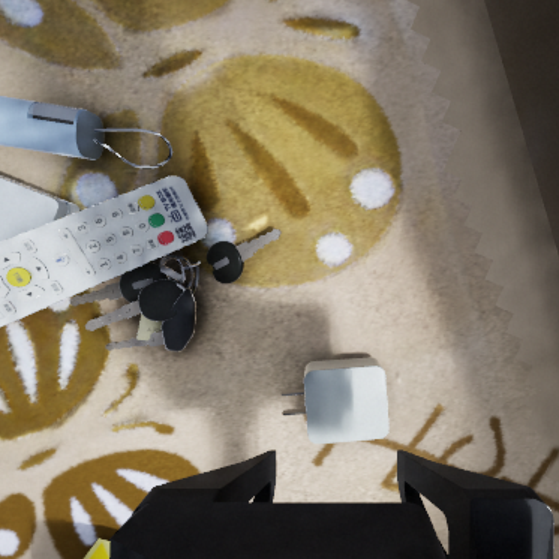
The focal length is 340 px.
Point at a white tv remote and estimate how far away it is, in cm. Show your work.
Location: (23, 280)
Edge pixels: (53, 221), (83, 290)
Size in the image = sqrt((83 - 53)**2 + (290 - 221)**2) = 75 px
Actual size ~ 4.2 cm
Distance = focal length * actual size / size in the image = 340 * 4.2 / 75 = 19.0 cm
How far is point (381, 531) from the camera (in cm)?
7.3
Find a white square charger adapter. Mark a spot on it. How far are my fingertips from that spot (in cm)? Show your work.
Where the fingertips would meet: pixel (336, 464), depth ~ 15.6 cm
White square charger adapter: pixel (339, 412), depth ~ 21.2 cm
Ahead = object depth - fingertip depth = 21.2 - 15.6 = 5.6 cm
Right of the fingertips ~ 0.3 cm
Down from the fingertips ~ 0.0 cm
Distance = sqrt(ahead**2 + right**2 + down**2) = sqrt(5.6**2 + 0.3**2 + 0.0**2) = 5.6 cm
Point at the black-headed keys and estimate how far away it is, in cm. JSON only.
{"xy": [164, 291], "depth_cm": 22.2}
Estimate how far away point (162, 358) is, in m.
0.232
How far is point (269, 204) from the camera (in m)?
0.233
